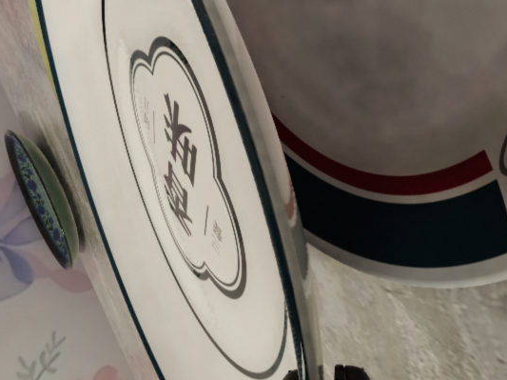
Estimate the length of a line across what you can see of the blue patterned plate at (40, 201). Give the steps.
Actual size: about 13.3 cm
Edge pixels: (15, 132), (75, 263)
Apparent size = sqrt((75 - 15)^2 + (263 - 132)^2) = 144 px
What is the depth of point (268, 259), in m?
0.117
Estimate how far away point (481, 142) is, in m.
0.122
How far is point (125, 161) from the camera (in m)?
0.209
